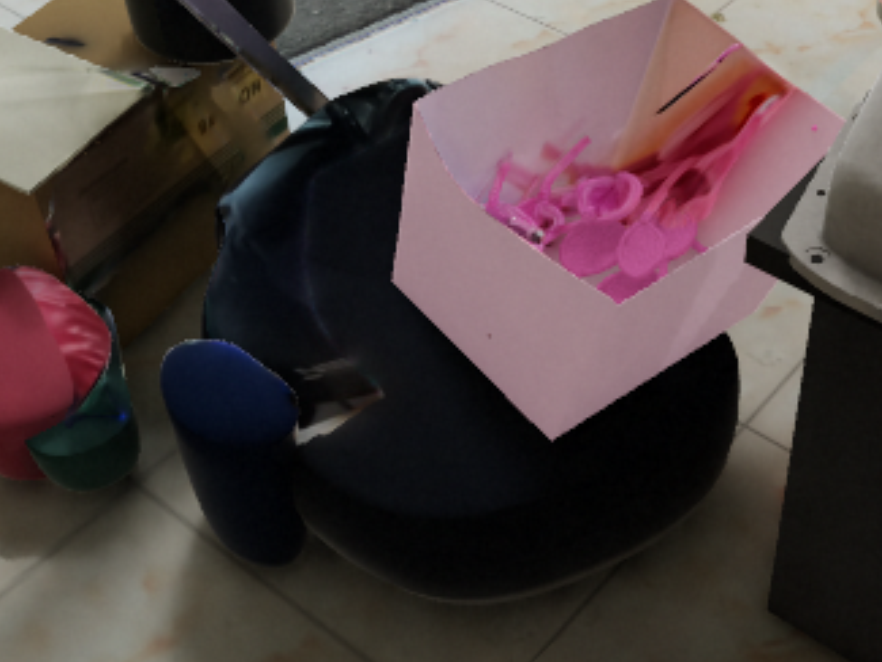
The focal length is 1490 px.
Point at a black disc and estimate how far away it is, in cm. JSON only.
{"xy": [476, 535], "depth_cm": 116.3}
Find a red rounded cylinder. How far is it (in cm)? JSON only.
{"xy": [17, 318], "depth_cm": 134.7}
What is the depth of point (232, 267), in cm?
129.6
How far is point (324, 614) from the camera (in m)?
1.283
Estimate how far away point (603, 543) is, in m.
1.230
